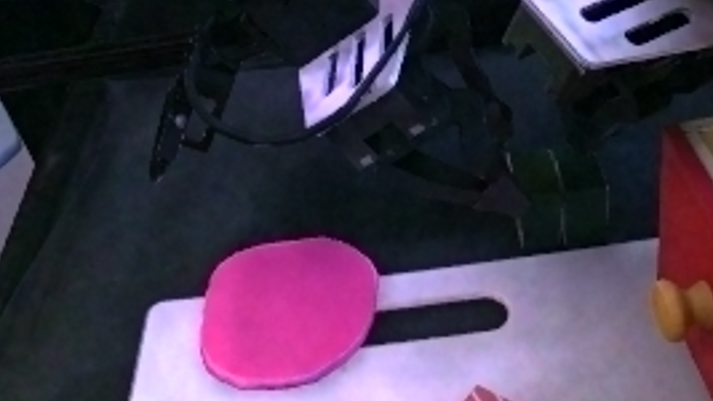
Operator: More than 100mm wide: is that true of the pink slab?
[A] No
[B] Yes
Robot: [A]
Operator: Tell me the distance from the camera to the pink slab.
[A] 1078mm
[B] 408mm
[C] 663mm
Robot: [B]
